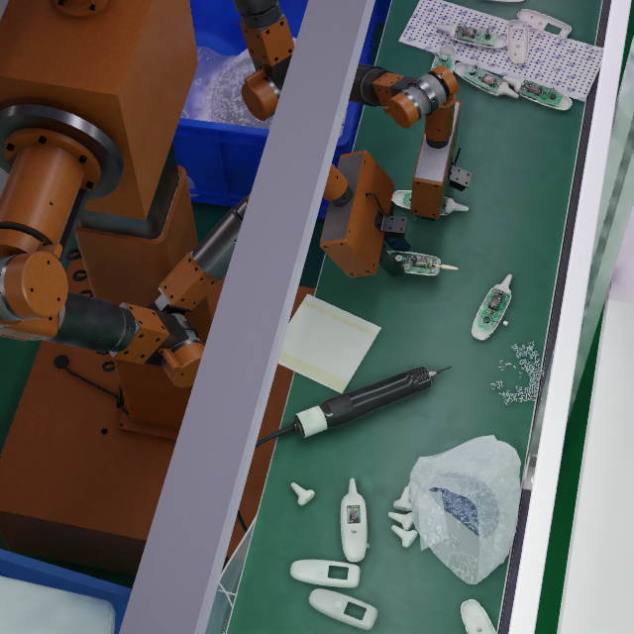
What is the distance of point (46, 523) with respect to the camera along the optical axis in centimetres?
255.0

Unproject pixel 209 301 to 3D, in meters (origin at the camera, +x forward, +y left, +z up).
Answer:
(2.750, 0.205, 0.029)

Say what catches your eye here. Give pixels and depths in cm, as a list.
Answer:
- translucent housing (401, 258): 214.5 cm
- white housing shell (321, 598): 192.4 cm
- clear plastic bag (452, 513): 198.0 cm
- white paper (331, 334): 213.3 cm
- black electric screwdriver (383, 389): 204.6 cm
- white label sheet (552, 59): 238.1 cm

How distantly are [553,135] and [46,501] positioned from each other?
3.553 ft

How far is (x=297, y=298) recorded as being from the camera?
2749 millimetres

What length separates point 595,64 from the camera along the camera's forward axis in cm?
236.9

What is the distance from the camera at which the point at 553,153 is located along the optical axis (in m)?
2.29

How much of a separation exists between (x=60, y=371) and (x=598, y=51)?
1125 millimetres

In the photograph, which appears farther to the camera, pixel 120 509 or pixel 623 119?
pixel 120 509

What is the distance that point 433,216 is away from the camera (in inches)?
83.66

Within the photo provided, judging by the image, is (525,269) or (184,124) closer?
(525,269)

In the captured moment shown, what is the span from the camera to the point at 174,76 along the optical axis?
1.90m

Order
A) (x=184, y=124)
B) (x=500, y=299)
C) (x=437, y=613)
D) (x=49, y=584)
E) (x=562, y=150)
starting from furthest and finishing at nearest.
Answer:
(x=184, y=124) > (x=49, y=584) > (x=562, y=150) > (x=500, y=299) > (x=437, y=613)

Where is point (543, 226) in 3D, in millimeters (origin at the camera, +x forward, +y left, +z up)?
(2222, -348, 140)

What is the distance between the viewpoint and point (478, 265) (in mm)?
2189

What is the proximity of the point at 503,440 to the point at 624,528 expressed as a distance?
1.946 ft

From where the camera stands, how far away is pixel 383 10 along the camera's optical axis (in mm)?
3223

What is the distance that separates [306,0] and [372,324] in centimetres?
117.8
